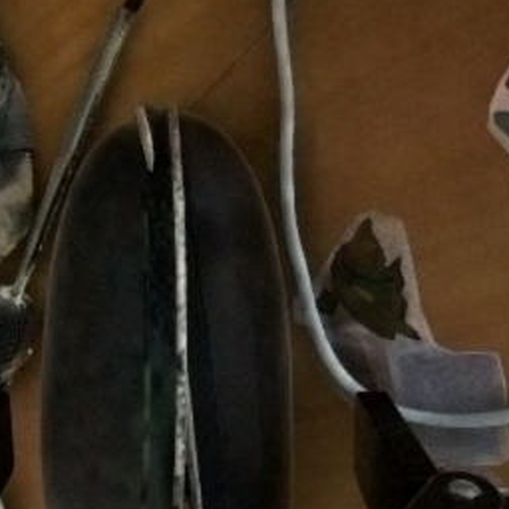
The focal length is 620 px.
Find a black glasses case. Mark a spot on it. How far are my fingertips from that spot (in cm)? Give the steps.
Where the fingertips would meet: pixel (185, 407), depth ≈ 15.7 cm
Black glasses case: pixel (118, 352), depth ≈ 12.9 cm
Forward = object depth − fingertip depth = 12.9 − 15.7 = -2.8 cm
Right of the fingertips ≈ -1.2 cm
Down from the fingertips ≈ -1.9 cm
Distance = √(forward² + right² + down²) = √((-2.8)² + (-1.2)² + (-1.9)²) = 3.6 cm
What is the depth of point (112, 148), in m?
0.14
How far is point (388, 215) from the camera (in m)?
0.17
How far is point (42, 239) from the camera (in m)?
0.23
